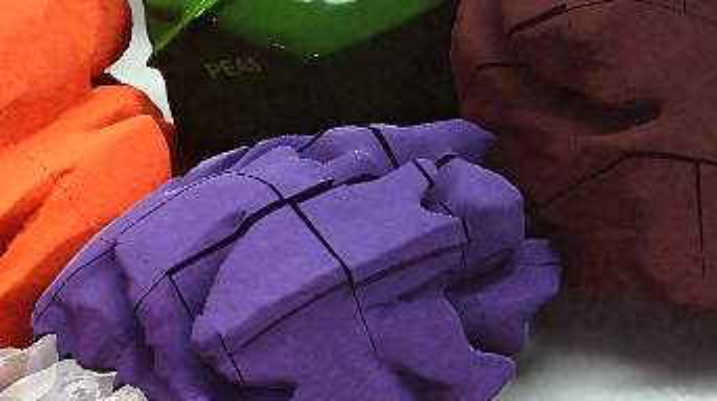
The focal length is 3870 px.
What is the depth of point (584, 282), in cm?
150.8
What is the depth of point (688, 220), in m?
1.484
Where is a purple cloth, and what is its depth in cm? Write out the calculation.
Position in the image: (356, 251)
Edge pixels: (56, 346), (557, 246)
Size in pixels = sqrt((557 - 56)^2 + (346 - 246)^2) = 511 px
Real size: about 20.3 cm
Distance from the camera = focal length * real size / size in pixels = 3870 * 20.3 / 511 = 153.7 cm
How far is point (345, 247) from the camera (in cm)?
142.9
